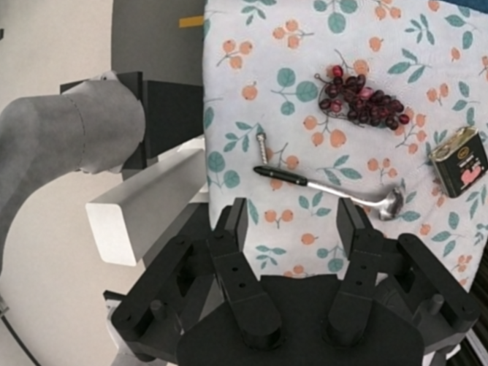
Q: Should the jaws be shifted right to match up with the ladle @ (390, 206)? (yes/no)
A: yes
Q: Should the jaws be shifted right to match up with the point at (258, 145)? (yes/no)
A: no
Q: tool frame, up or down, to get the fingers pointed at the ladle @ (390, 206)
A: Go down.
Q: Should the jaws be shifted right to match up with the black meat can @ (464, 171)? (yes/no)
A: yes
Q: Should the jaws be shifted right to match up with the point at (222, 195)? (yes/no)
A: no
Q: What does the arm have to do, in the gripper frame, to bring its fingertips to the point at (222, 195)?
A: Using the gripper's own axes, the move from the fingertips to the point at (222, 195) is 0.109 m to the left, 0.122 m down and 0.250 m forward.
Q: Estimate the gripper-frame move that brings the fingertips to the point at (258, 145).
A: Measured from the fingertips in the gripper's own frame, the point at (258, 145) lies 0.045 m to the left, 0.037 m down and 0.261 m forward.
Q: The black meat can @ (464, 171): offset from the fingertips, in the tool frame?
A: It's 0.313 m to the right, 0.062 m down and 0.212 m forward.
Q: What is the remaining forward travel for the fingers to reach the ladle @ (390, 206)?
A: That'd be 0.204 m.
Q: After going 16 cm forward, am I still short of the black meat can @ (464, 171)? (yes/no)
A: yes
